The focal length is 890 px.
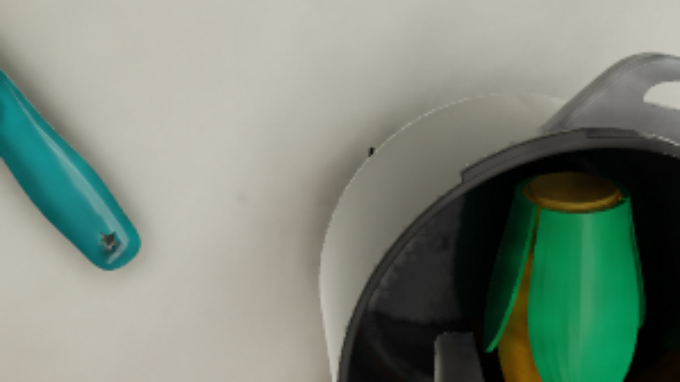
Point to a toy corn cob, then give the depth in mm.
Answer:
(581, 269), 233 mm

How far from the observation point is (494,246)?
0.897 ft

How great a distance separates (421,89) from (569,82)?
46mm

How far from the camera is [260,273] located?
0.28 m

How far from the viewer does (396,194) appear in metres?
0.21

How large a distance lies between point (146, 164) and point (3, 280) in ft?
0.18

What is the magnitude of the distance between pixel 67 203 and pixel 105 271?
0.03m

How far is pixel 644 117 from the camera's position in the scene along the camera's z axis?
0.630 feet

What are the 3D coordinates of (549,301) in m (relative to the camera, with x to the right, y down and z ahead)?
(0.056, 0.030, 0.236)

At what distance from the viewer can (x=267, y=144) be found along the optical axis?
269mm

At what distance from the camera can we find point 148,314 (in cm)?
27.5

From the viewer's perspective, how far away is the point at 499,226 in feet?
0.89

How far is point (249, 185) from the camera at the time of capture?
271 millimetres

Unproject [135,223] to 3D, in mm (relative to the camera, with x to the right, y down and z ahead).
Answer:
(-61, 10, 269)
